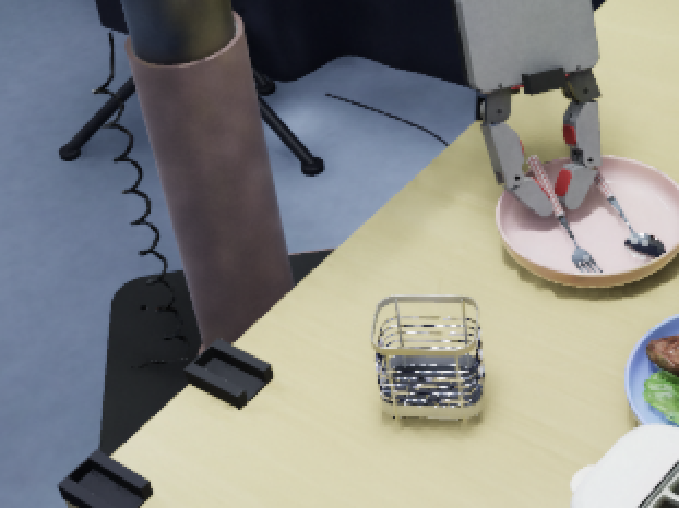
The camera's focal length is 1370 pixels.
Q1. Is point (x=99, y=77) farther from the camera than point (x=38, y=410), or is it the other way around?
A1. Point (x=99, y=77)

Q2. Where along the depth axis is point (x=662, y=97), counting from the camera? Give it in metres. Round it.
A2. 1.7 meters

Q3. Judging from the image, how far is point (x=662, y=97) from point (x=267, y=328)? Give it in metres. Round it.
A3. 0.6 meters

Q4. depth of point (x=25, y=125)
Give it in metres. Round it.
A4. 3.2 meters

